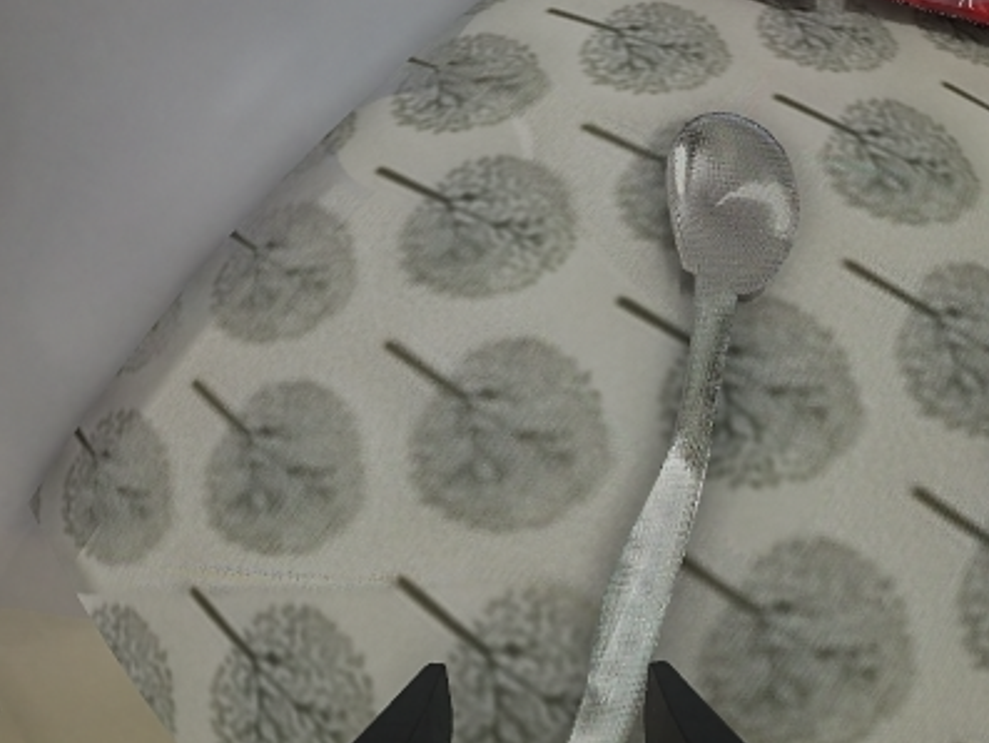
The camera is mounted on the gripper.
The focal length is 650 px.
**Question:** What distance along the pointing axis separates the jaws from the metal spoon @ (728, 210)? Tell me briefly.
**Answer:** About 0.096 m along the axis.

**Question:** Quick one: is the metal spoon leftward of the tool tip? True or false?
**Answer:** False

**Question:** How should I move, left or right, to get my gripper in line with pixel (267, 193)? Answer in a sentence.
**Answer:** It's left for pixel (267, 193).

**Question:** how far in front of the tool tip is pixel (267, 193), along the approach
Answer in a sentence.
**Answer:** I'd say 0.139 m.

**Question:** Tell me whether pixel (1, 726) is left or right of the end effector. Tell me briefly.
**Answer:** Left, I think.

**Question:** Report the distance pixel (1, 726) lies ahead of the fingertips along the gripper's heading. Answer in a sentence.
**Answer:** It's 0.024 m.

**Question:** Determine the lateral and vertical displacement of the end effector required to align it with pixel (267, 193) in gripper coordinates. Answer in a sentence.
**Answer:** Shift 0.097 m left and 0.077 m up.

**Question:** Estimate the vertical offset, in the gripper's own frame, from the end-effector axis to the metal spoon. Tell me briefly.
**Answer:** 0.071 m up relative to the gripper axis.

